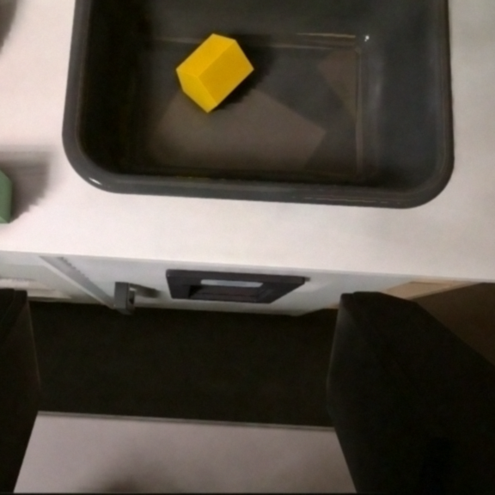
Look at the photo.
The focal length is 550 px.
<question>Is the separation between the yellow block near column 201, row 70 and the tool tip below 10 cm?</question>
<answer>no</answer>
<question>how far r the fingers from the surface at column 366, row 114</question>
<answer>Estimated at 36.3 cm.</answer>
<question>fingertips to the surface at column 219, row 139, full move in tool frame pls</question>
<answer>In the tool frame, the offset from the fingertips to the surface at column 219, row 139 is 2.8 cm right, 6.1 cm down and 32.2 cm forward.</answer>
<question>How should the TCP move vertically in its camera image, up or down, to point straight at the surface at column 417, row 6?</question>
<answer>Up, in the camera frame.</answer>
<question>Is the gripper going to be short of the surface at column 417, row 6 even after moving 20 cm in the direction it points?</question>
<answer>yes</answer>
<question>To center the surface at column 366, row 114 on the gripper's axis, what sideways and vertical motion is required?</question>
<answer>The gripper should go 13.8 cm right and 4.5 cm down.</answer>
